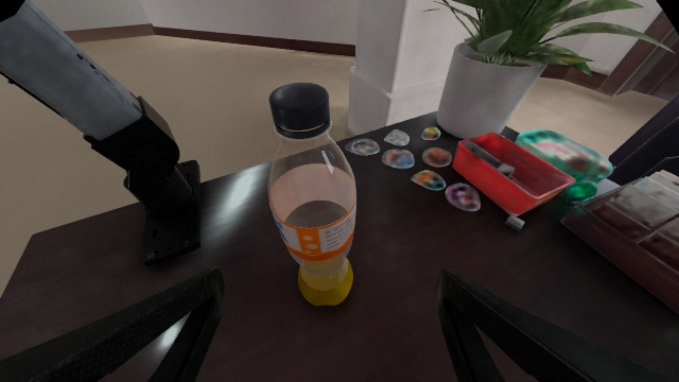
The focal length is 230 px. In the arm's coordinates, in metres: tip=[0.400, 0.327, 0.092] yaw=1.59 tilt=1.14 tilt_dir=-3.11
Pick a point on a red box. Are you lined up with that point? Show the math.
Red box: at (536, 191)
Spot straight below the gripper: (337, 350)
Offset right in the image ≈ 0.328 m
Offset up in the image ≈ 0.217 m
Image right, in the arm's axes = (cos(yaw), sin(yaw)) = (cos(1.59), sin(1.59)) = (-0.019, 1.000)
Image up, in the arm's axes = (-sin(yaw), cos(yaw)) = (-1.000, -0.019)
Move = offset right × image right + offset up × image up = 0.328 × (-0.019, 1.000) + 0.217 × (-1.000, -0.019) = (-0.223, 0.324) m
New position = tip + move = (0.400, 0.327) + (-0.223, 0.324) = (0.177, 0.651) m
Distance to move = √((-0.223)² + 0.324²) = 0.393 m
Lined up (within 0.02 m)? 0.393 ≥ 0.02, so no
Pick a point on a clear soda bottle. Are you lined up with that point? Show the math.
Clear soda bottle: at (326, 186)
Spot straight below the gripper: (337, 350)
Offset right in the image ≈ -0.003 m
Offset up in the image ≈ 0.049 m
Image right, in the arm's axes = (cos(yaw), sin(yaw)) = (cos(1.59), sin(1.59)) = (-0.019, 1.000)
Image up, in the arm's axes = (-sin(yaw), cos(yaw)) = (-1.000, -0.019)
Move = offset right × image right + offset up × image up = -0.003 × (-0.019, 1.000) + 0.049 × (-1.000, -0.019) = (-0.049, -0.004) m
New position = tip + move = (0.400, 0.327) + (-0.049, -0.004) = (0.351, 0.323) m
Distance to move = √((-0.049)² + (-0.004)²) = 0.049 m
Lined up (within 0.02 m)? 0.049 ≥ 0.02, so no
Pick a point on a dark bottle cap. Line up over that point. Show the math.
Dark bottle cap: at (293, 100)
Spot straight below the gripper: (337, 350)
Offset right in the image ≈ -0.016 m
Offset up in the image ≈ 0.060 m
Image right, in the arm's axes = (cos(yaw), sin(yaw)) = (cos(1.59), sin(1.59)) = (-0.019, 1.000)
Image up, in the arm's axes = (-sin(yaw), cos(yaw)) = (-1.000, -0.019)
Move = offset right × image right + offset up × image up = -0.016 × (-0.019, 1.000) + 0.060 × (-1.000, -0.019) = (-0.060, -0.017) m
New position = tip + move = (0.400, 0.327) + (-0.060, -0.017) = (0.340, 0.310) m
Distance to move = √((-0.060)² + (-0.017)²) = 0.062 m
Lined up before moving (within 0.02 m)? 0.062 ≥ 0.02, so no
